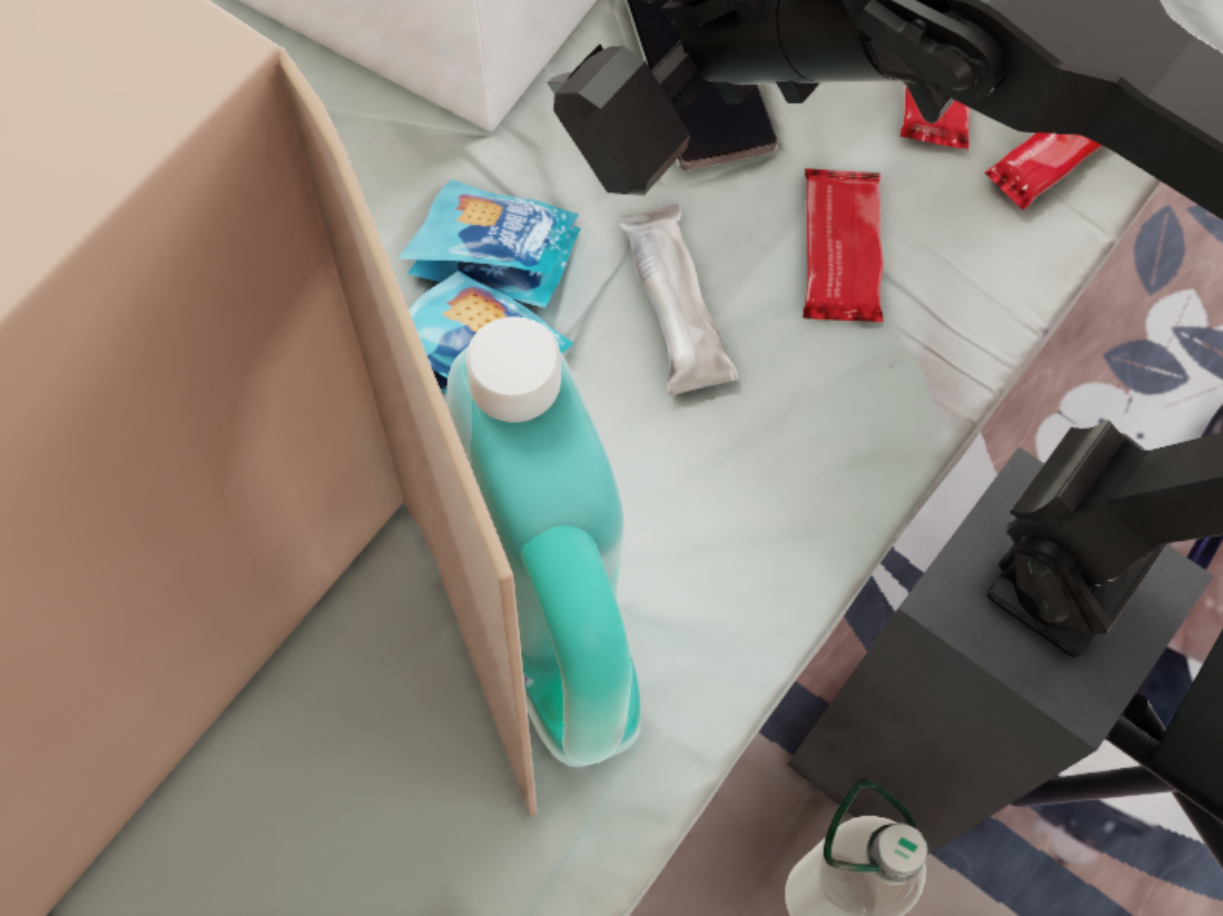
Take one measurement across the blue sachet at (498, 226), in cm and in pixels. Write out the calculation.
Actual size ≈ 10.1 cm
Opposite edges: (426, 219), (567, 233)
Apparent size = √((567 − 426)² + (233 − 219)²) = 142 px
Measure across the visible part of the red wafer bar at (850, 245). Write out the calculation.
Actual size ≈ 5.1 cm
Opposite edges: (806, 244), (882, 246)
Apparent size = √((882 − 806)² + (246 − 244)²) = 76 px
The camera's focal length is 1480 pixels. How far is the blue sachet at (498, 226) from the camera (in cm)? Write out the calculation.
Depth = focal length × actual size / apparent size = 1480 × 10.1 / 142 = 105.3 cm
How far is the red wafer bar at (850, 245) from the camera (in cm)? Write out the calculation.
Depth = focal length × actual size / apparent size = 1480 × 5.1 / 76 = 99.3 cm
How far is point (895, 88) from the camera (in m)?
1.078
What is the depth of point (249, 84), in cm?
54.0
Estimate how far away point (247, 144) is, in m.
0.563
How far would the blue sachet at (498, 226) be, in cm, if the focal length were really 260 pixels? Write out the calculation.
Depth = focal length × actual size / apparent size = 260 × 10.1 / 142 = 18.5 cm
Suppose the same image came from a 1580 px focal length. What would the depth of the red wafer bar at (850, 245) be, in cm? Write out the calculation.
Depth = focal length × actual size / apparent size = 1580 × 5.1 / 76 = 106.0 cm
